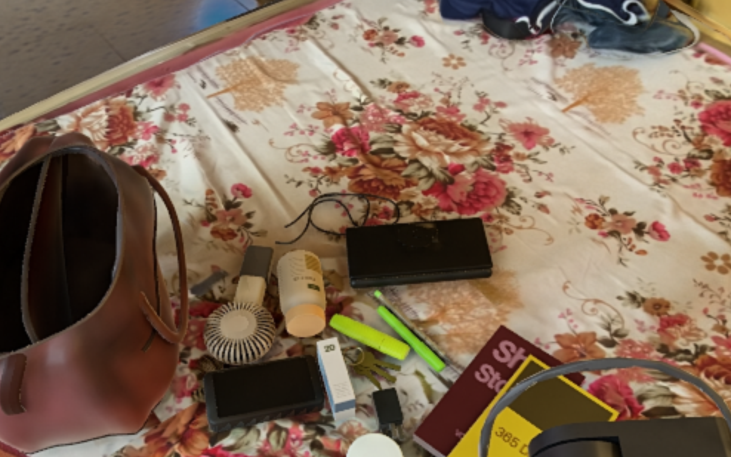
As the crow flies, the spot at pixel [349, 262] to the black wallet at [446, 240] is 134 mm.
The range from the camera to the black wallet at [446, 240] is 972 mm.
The black power bank at [249, 391] is at a depth of 823 mm.
From the spot at pixel [629, 453] to the brown leather handbag at [30, 232] it is 642 mm.
Along the camera's viewing axis, the purple covered book at [496, 374] is 838 mm out.
Looking through the camera, the spot at pixel [349, 262] is about 954 mm away.
Of the black charger adapter at [386, 408] and the spot at pixel [255, 227], the more distant from the viewpoint is the spot at pixel [255, 227].
